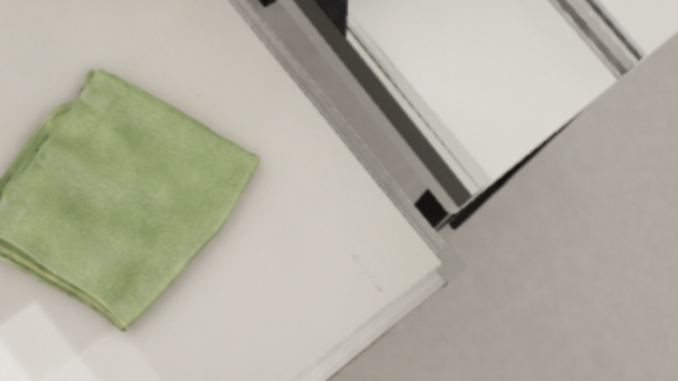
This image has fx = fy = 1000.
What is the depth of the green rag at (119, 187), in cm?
75.5
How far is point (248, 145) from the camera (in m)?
0.804
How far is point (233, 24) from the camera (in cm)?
83.6
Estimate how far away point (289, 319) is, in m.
0.766
